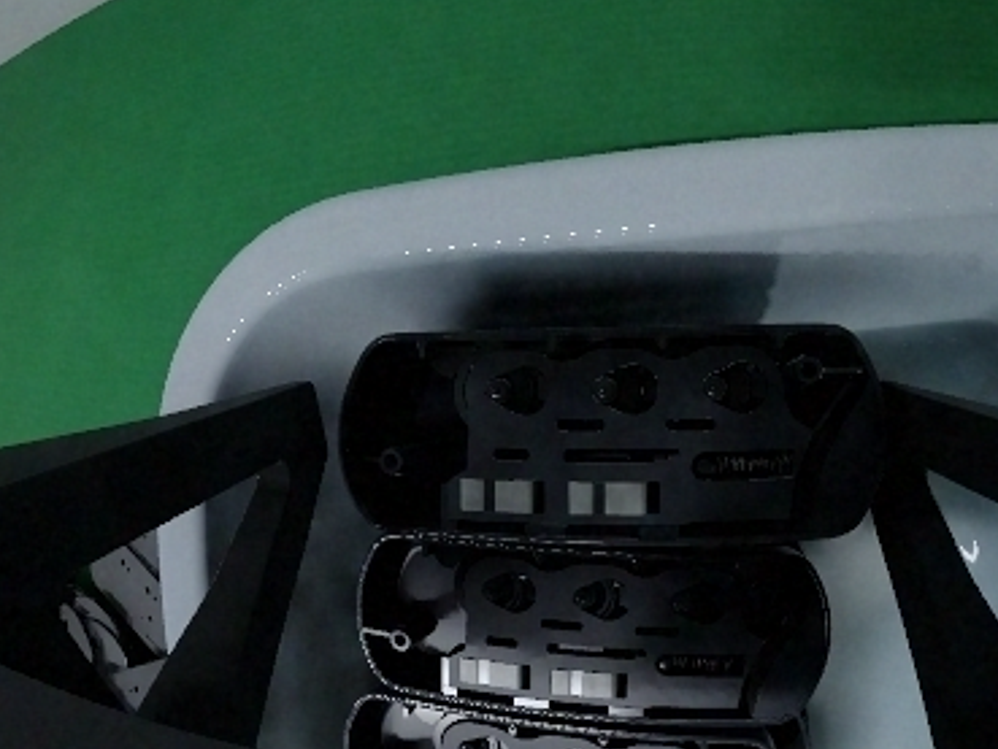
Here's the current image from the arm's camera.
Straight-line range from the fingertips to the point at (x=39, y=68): 39.0 cm.
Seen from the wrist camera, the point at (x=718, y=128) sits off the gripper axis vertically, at 3.4 cm up.
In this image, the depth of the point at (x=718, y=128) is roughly 16.9 cm.
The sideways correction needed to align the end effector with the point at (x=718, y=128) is 3.6 cm right.
